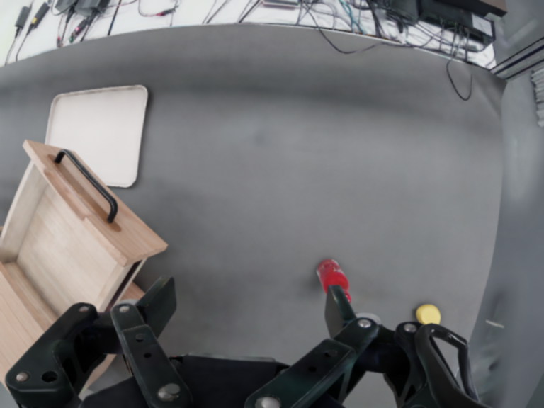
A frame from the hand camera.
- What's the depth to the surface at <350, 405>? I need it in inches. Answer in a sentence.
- Measured from the camera, the surface at <350, 405> is 25.0 in away.
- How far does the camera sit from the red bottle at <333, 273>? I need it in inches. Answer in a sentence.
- Seen from the camera, the red bottle at <333, 273> lies at a depth of 20.1 in.
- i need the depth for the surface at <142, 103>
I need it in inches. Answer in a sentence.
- The distance from the camera to the surface at <142, 103> is 24.5 in.
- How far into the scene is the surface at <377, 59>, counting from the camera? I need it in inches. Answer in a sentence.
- Measured from the camera, the surface at <377, 59> is 23.1 in away.
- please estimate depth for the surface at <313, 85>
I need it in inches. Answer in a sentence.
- The surface at <313, 85> sits 23.6 in from the camera.
